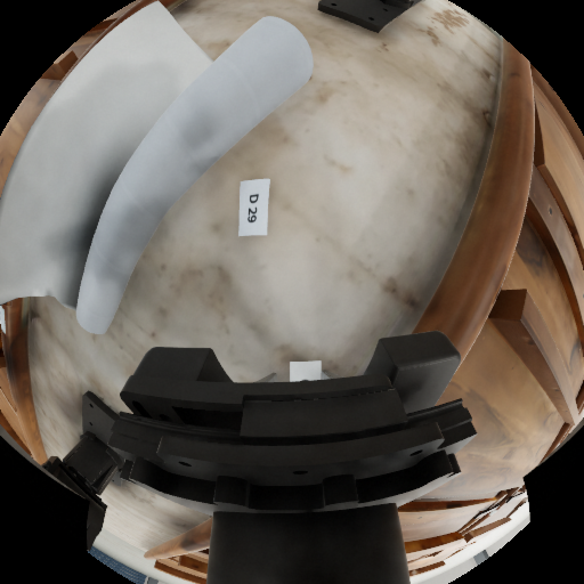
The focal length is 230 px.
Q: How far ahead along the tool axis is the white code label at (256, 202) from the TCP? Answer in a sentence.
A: In the gripper's forward direction, the gap from the tips to the white code label at (256, 202) measures 3.9 cm.
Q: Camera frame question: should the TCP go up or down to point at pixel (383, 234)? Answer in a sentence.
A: To point right at pixel (383, 234), the image-frame shift for the gripper is up.
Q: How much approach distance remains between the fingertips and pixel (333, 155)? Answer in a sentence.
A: Only counting the approach direction, pixel (333, 155) is forward of the fingertip plane by 5.3 cm.
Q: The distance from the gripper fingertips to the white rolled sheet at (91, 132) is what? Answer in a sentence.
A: The white rolled sheet lies roughly 21.5 cm from the fingertips.
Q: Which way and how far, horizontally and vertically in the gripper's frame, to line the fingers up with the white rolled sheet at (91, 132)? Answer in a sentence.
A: The sideways and vertical offset from the gripper's axis to the white rolled sheet at (91, 132) is 12.4 cm left and 17.6 cm up.
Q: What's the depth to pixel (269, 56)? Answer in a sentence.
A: Pixel (269, 56) lies at roughly 7.0 cm from the camera.
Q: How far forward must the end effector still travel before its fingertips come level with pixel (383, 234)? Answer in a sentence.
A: Only counting the approach direction, pixel (383, 234) is forward of the fingertip plane by 3.5 cm.
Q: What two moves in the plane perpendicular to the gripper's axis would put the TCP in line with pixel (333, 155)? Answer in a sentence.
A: To center pixel (333, 155) on the tool axis, the gripper moves 2.4 cm right and 14.4 cm up.
